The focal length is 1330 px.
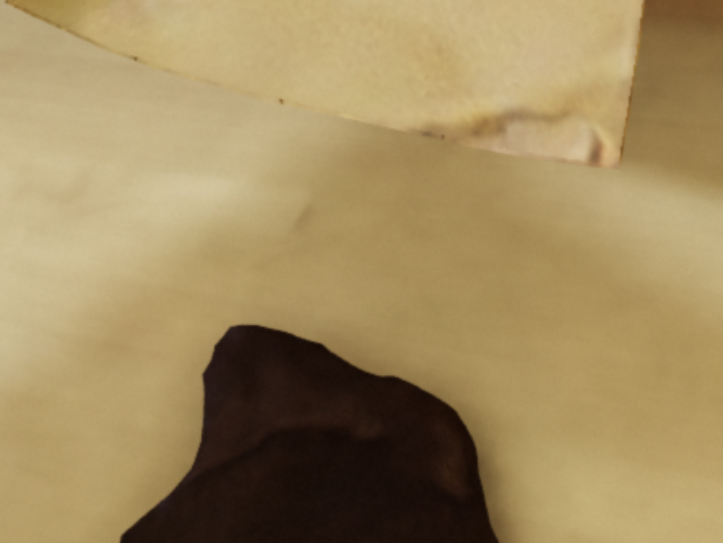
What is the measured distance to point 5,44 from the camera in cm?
55.1

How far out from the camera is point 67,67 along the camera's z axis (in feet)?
1.725

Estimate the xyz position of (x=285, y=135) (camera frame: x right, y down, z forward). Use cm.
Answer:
(-2.5, -4.5, 45.5)

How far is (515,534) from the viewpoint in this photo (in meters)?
0.325

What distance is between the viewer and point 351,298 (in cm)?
39.6

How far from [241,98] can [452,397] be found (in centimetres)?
16.5

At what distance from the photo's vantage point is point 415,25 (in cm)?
26.3

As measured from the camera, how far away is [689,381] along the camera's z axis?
0.336 meters

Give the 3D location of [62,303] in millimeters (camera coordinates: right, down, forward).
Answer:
(-95, 10, 438)

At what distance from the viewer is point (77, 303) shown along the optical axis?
1.430ft

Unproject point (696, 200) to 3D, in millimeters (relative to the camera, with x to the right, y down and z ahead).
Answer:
(96, -20, 374)

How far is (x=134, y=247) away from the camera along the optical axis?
0.444 metres

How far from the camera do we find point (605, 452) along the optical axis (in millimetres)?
331
